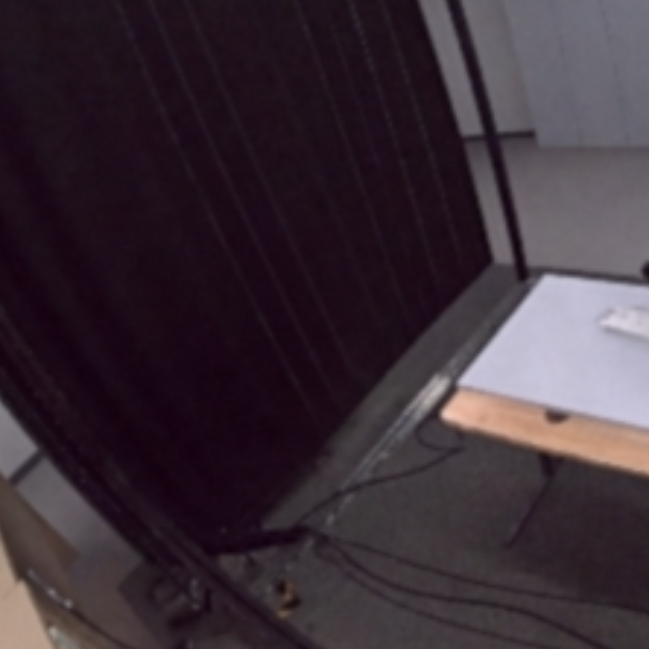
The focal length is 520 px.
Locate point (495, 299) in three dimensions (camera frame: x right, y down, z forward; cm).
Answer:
(86.4, -13.5, 254.4)

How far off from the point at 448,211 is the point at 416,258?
35.5 centimetres

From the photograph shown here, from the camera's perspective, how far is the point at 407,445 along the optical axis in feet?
6.310

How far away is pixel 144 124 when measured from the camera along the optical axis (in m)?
1.435

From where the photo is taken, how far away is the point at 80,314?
139.9cm

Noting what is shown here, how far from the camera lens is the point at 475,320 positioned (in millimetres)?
2459

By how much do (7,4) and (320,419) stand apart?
1.839 m

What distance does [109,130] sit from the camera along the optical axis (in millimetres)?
1337

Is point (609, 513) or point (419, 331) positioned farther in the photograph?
point (419, 331)

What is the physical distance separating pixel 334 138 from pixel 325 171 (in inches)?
5.21

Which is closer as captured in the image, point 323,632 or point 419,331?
point 323,632

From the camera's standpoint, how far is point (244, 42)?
161.0cm

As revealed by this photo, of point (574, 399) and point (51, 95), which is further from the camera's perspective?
point (51, 95)

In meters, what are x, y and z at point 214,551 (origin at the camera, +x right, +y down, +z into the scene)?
(-0.346, 0.665, 1.439)

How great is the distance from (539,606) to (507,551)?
21.8cm

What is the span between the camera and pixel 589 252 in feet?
8.528

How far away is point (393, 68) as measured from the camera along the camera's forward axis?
2115 mm
